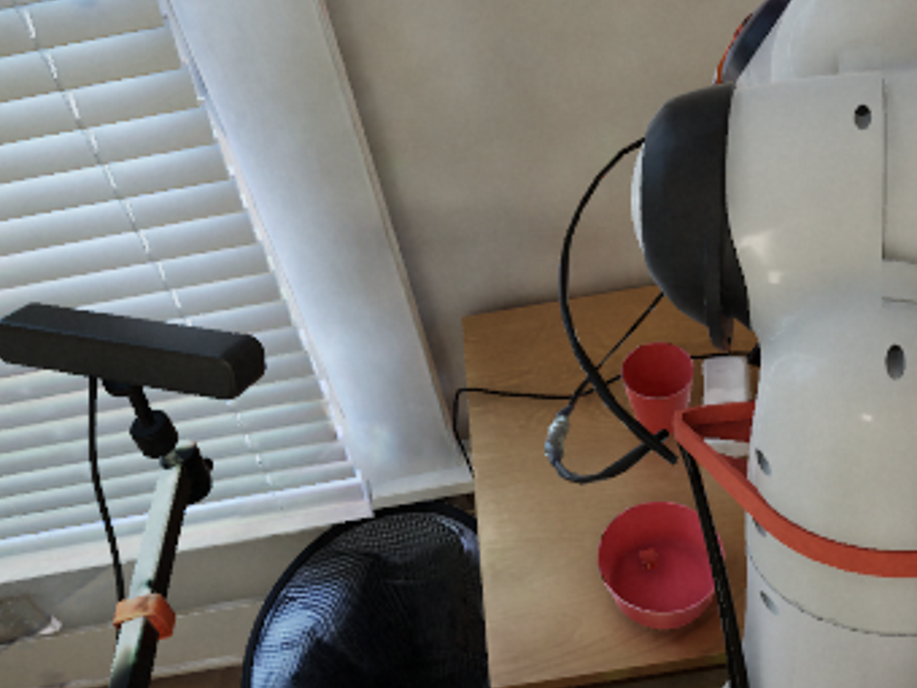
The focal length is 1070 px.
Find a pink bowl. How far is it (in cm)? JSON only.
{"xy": [629, 586], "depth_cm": 103.5}
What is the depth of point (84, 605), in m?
1.726
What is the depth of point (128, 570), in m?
1.671
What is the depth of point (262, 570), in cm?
171.0
